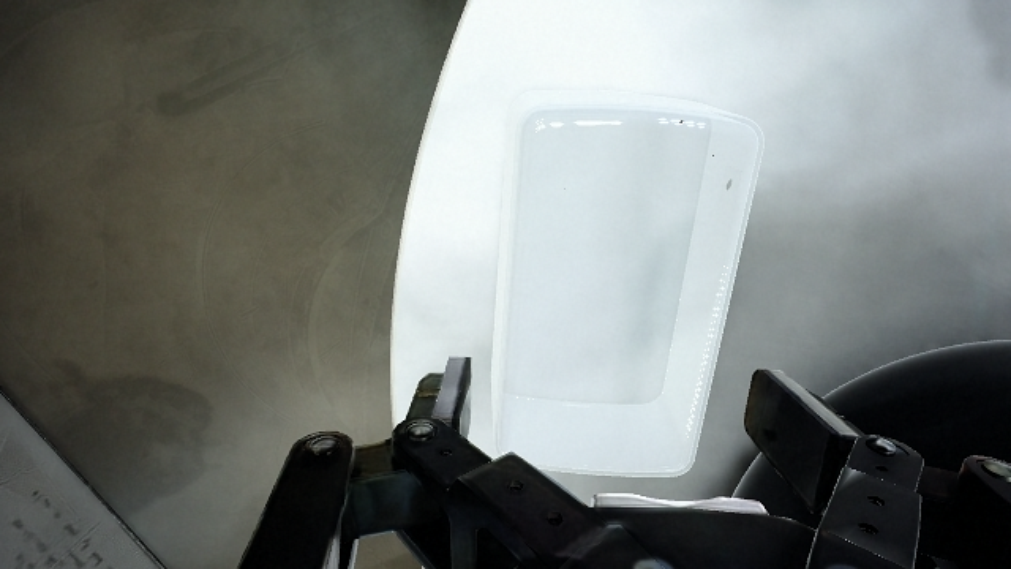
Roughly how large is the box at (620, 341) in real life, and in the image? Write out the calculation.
Actual span ~ 13.6 cm
Endpoints: (611, 475), (638, 93)
Span in the image = sqrt((638 - 611)**2 + (475 - 93)**2) = 383 px
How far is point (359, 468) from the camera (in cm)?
10.5
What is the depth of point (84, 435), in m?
1.14
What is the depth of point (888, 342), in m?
0.25
